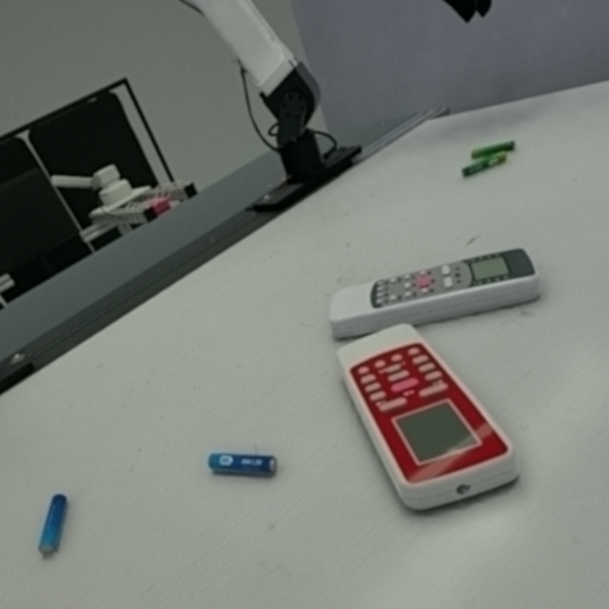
Please report the distance between the lens and the white remote control at x=453, y=283. [m]
Answer: Approximately 0.335 metres.
How much more remote from the camera is pixel x=563, y=31 than pixel x=214, y=283, in m?
Answer: Roughly 0.197 metres.
need distance pixel x=253, y=376 to pixel x=214, y=283
[m]
Answer: ~0.238 metres
Is pixel x=144, y=469 more remote from the camera than pixel x=329, y=479?
Answer: Yes
Which one is deeper in the image, pixel x=124, y=578 or pixel x=253, y=376?
Answer: Pixel x=253, y=376 is the farther one.
I'd like the distance from the camera to pixel x=542, y=30. [m]
Answer: Depth: 0.770 metres.
